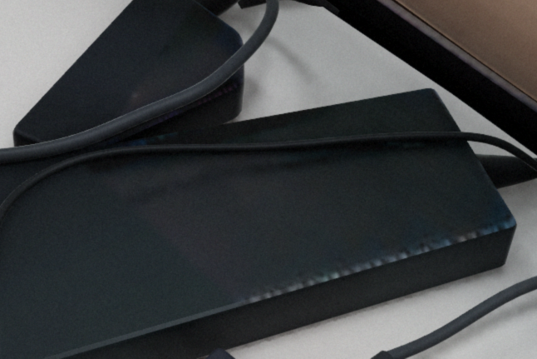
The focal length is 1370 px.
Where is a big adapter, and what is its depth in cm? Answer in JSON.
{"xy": [337, 250], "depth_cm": 54.7}
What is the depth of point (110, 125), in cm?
57.0
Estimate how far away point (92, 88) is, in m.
0.60
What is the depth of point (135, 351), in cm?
51.4
